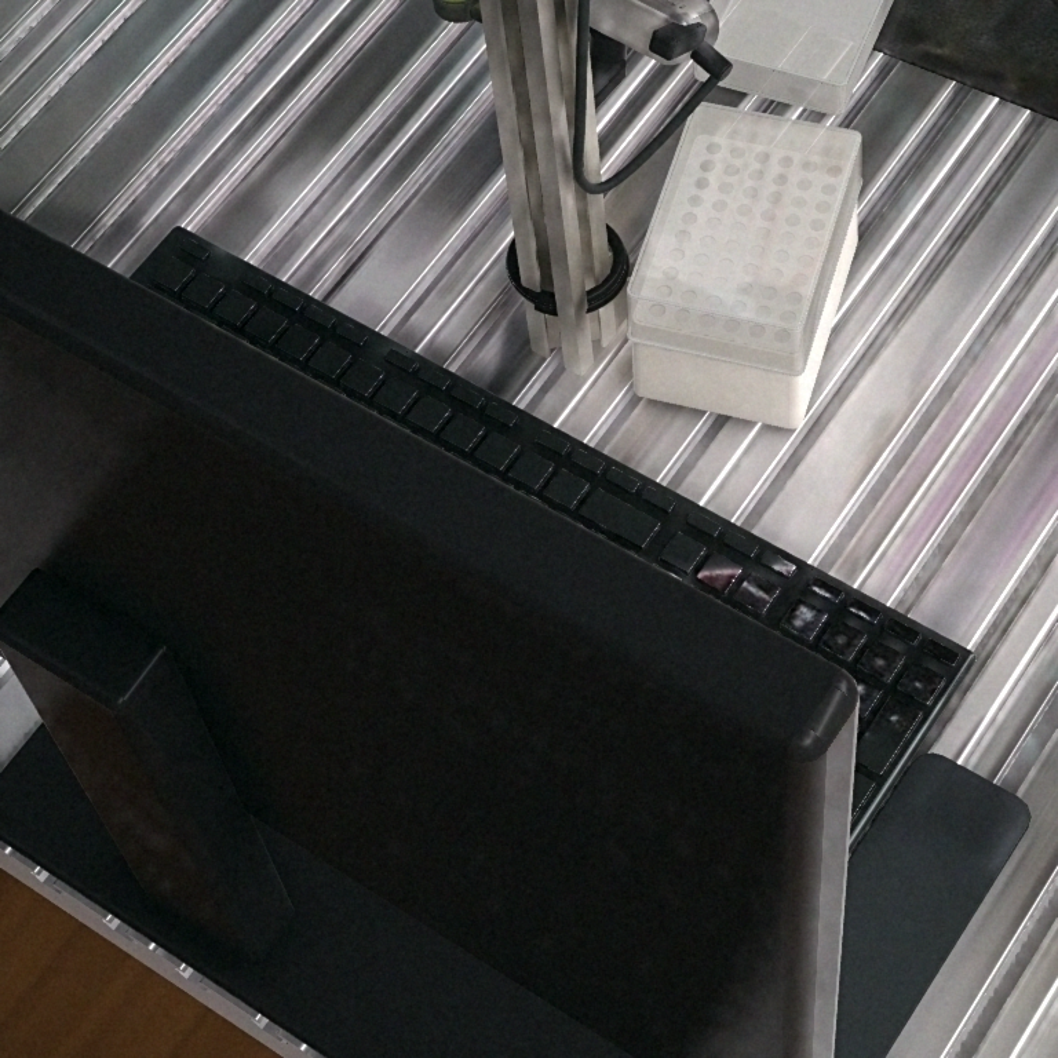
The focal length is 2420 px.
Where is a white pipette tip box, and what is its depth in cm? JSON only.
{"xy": [769, 295], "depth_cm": 104.9}
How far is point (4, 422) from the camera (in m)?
0.707
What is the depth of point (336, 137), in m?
1.219
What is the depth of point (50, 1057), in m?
1.774
